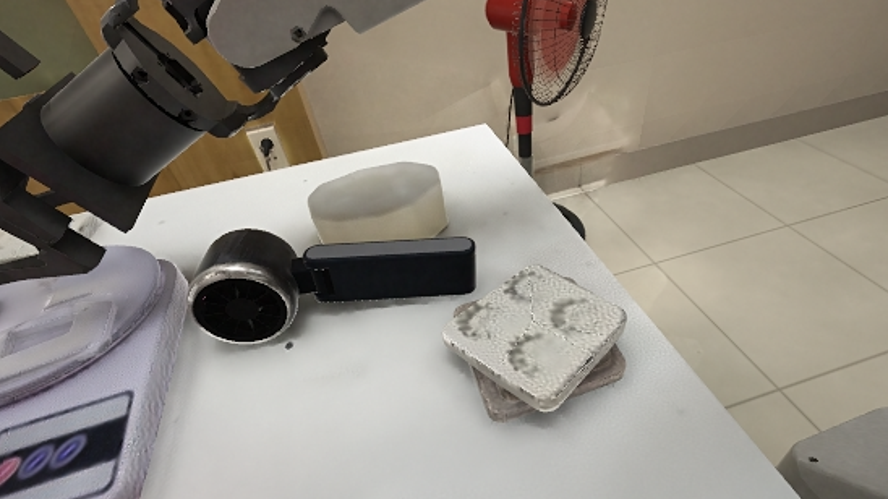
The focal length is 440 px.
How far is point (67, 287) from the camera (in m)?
0.30
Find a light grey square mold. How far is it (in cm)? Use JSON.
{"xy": [517, 326], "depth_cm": 24.2}
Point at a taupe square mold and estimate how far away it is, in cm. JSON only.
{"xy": [496, 399], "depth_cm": 22.6}
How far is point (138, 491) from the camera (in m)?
0.22
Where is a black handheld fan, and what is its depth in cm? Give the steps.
Position in the image: (221, 294)
Endpoints: (189, 285), (476, 285)
Size in pixels = 476 - 189 = 287 px
Actual size ≈ 16.8 cm
Distance = focal length * actual size / size in pixels = 440 * 16.8 / 287 = 25.8 cm
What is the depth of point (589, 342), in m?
0.23
